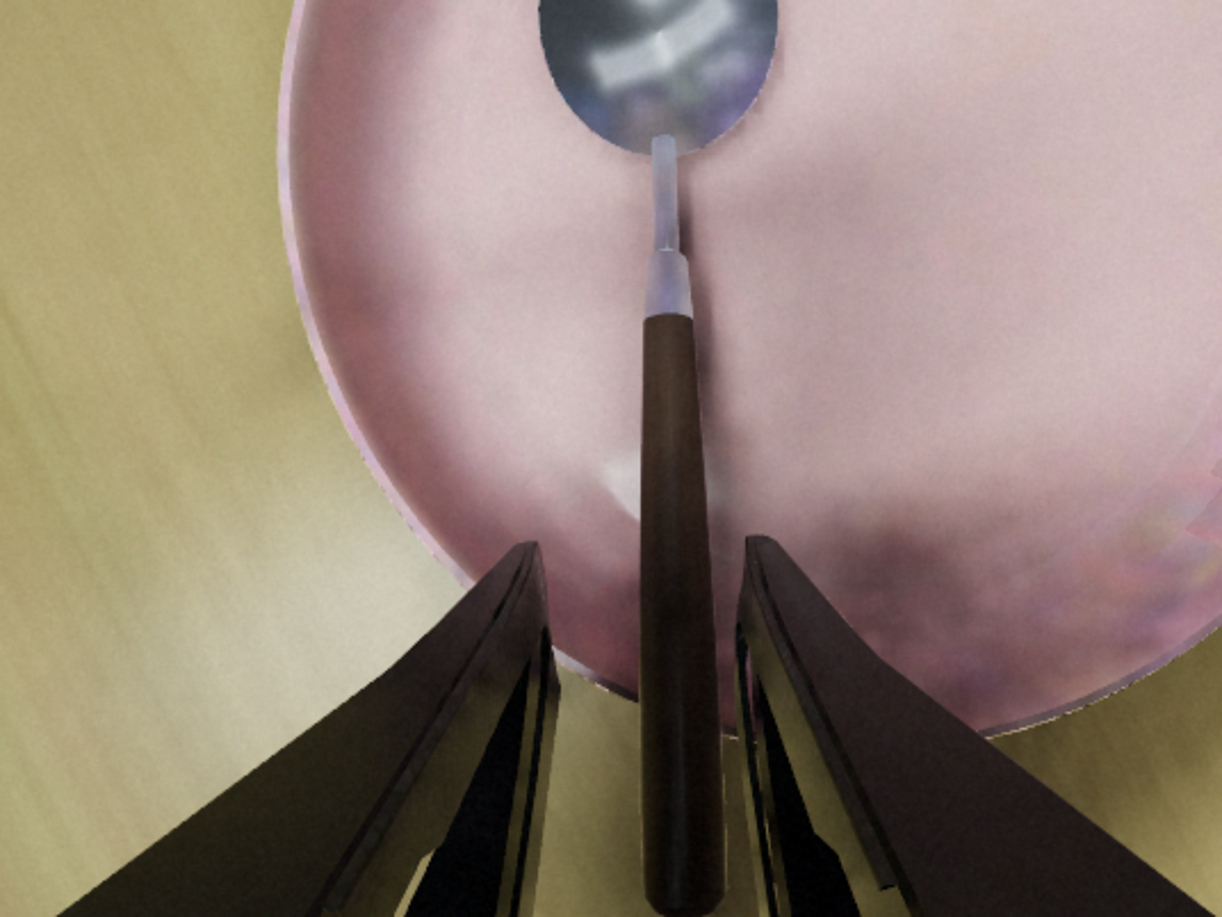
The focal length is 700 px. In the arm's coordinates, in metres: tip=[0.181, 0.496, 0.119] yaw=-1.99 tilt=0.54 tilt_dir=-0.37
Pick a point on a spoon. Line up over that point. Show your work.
Spoon: pixel (664, 42)
Where the gripper would land: (645, 548)
Error right in the picture ≈ 0.006 m
Error up in the picture ≈ 0.100 m
Picture right, in the arm's axes = (cos(yaw), sin(yaw)) = (cos(-1.99), sin(-1.99)) = (-0.407, -0.913)
Picture up, in the arm's axes = (-sin(yaw), cos(yaw)) = (0.913, -0.407)
Move = error right × picture right + error up × picture up = 0.006 × (-0.407, -0.913) + 0.100 × (0.913, -0.407) = (0.089, -0.046) m
New position = tip + move = (0.181, 0.496) + (0.089, -0.046) = (0.270, 0.450) m
Length of the move = √(0.089² + (-0.046)²) = 0.100 m
Already lined up (within 0.02 m)? 0.100 ≥ 0.02, so no
